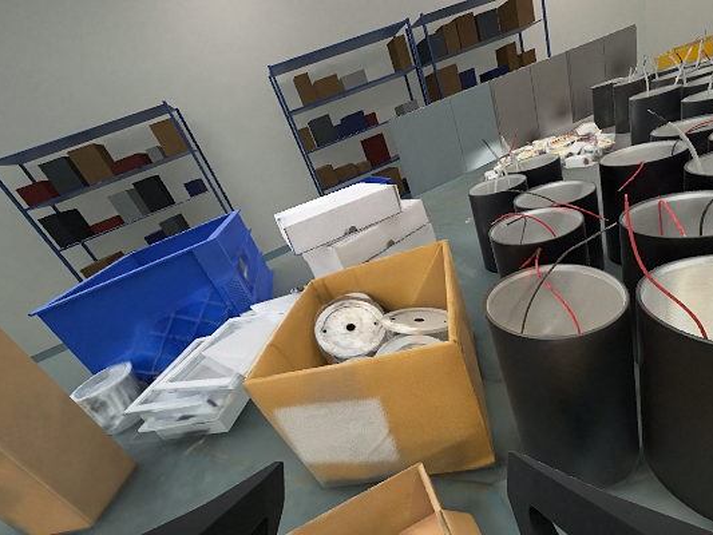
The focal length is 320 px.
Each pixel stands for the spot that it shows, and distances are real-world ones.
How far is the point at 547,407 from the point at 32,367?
21.79 inches

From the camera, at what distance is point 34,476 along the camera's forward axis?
38.4cm

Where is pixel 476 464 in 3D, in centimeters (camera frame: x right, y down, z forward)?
(11.2, 18.2, 28.8)

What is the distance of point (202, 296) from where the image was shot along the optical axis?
68.4 cm

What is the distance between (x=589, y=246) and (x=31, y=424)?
68.7cm

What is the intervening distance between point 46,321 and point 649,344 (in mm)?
879

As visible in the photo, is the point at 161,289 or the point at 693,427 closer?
the point at 693,427

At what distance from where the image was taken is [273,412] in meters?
0.30

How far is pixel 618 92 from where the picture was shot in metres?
0.97

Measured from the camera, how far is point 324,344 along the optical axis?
0.40 m

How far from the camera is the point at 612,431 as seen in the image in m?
0.22

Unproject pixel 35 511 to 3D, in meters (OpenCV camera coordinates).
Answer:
(-0.380, 0.291, 0.415)

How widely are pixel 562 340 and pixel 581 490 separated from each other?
14.9 centimetres

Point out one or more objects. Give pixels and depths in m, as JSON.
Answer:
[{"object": "open brown cardboard box", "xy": [401, 395], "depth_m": 0.263}, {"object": "black cylinder", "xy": [551, 408], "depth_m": 0.220}]

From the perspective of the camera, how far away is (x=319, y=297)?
459mm

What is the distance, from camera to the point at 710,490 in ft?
0.62

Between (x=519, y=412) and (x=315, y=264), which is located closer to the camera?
(x=519, y=412)

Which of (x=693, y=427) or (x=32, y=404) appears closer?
(x=693, y=427)
